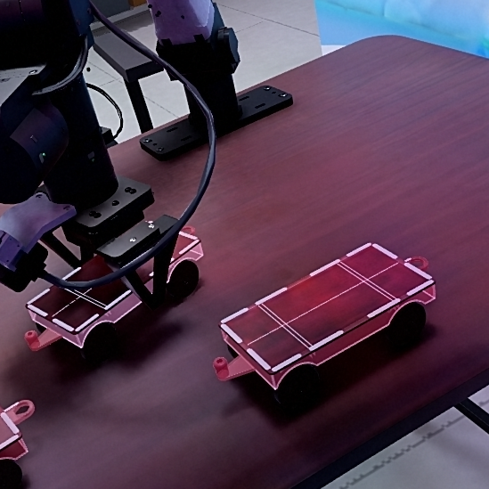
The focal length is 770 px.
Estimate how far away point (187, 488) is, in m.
0.525
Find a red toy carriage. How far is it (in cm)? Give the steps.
Position in the image: (347, 309)
Opposite edges: (230, 379), (428, 274)
Size in the image = √((428 - 230)² + (379 - 274)²) = 224 px
True size ≈ 16.9 cm
Depth = focal length · true size / size in the image = 770 · 16.9 / 224 = 58.1 cm
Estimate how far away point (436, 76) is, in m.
0.975
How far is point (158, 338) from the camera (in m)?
0.665
